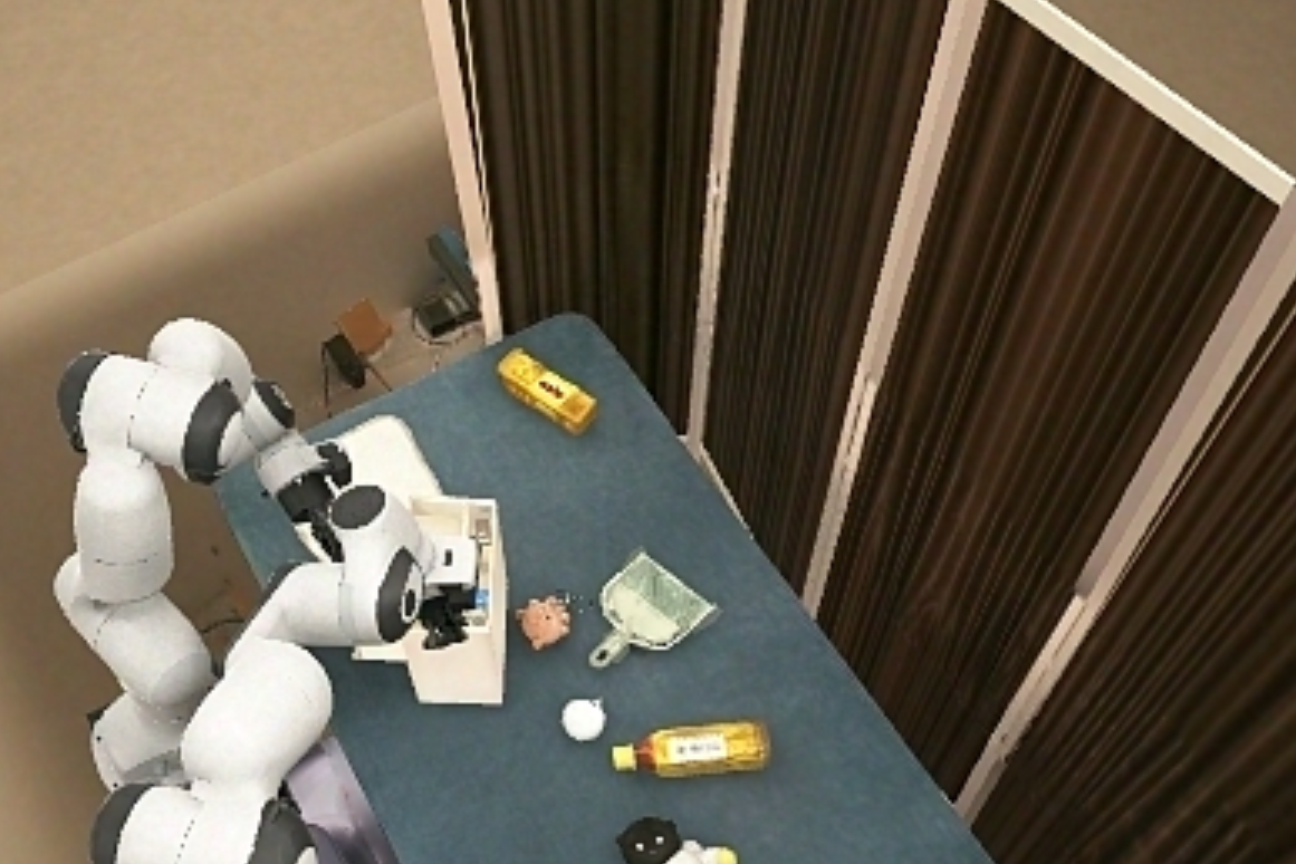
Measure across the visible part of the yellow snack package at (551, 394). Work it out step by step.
Physical span ≈ 18.6 cm
Edges: (501, 361), (591, 421)
Span in the image = √((591 − 501)² + (421 − 361)²) = 108 px
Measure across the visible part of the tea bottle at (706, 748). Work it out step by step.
Physical span ≈ 18.9 cm
Edges: (633, 756), (769, 743)
Span in the image = √((769 − 633)² + (756 − 743)²) = 137 px
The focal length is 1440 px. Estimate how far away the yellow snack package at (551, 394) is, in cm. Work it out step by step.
Depth = focal length × physical span ÷ span in the image = 1440 × 18.6 ÷ 108 = 248.0 cm
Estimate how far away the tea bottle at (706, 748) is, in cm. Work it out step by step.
Depth = focal length × physical span ÷ span in the image = 1440 × 18.9 ÷ 137 = 198.7 cm
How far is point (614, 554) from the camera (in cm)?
224.3
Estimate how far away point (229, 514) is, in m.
2.329
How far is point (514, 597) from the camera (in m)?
2.215
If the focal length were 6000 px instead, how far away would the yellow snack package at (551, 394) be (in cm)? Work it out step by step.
Depth = focal length × physical span ÷ span in the image = 6000 × 18.6 ÷ 108 = 1033.3 cm
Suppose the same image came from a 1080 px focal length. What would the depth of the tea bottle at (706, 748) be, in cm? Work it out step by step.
Depth = focal length × physical span ÷ span in the image = 1080 × 18.9 ÷ 137 = 149.0 cm
